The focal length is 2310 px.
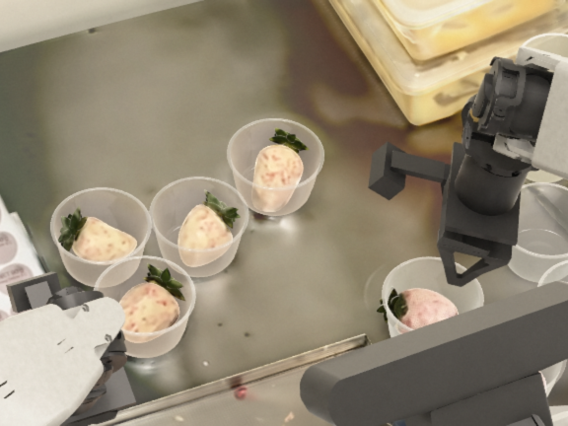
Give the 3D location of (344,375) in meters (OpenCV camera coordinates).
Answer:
(0.032, 0.086, 1.227)

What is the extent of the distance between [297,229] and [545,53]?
0.480 meters

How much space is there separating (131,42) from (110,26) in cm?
3.5

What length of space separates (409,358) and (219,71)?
1.293 metres

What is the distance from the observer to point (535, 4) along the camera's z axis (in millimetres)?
2396

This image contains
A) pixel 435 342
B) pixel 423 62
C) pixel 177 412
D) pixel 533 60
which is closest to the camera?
pixel 435 342

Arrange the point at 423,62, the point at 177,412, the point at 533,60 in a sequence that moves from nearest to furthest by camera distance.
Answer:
the point at 533,60, the point at 177,412, the point at 423,62

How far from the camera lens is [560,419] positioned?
4.447 feet

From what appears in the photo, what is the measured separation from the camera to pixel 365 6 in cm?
243.8

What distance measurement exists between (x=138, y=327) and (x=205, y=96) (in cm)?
34.7

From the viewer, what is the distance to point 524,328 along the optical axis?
1.256 metres

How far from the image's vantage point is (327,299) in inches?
90.41

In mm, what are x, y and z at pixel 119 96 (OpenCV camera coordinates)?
(-176, -125, 2468)

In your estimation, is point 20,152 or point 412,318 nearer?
point 412,318

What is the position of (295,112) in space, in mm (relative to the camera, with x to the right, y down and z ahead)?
(12, -107, 2463)

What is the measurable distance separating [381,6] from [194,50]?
0.914ft

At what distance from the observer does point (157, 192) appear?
2.380 meters

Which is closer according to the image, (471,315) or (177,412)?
(471,315)

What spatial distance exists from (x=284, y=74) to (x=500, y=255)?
0.521 m

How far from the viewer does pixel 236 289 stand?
7.546ft

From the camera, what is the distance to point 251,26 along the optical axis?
254.7 cm

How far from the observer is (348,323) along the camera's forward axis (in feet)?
7.470
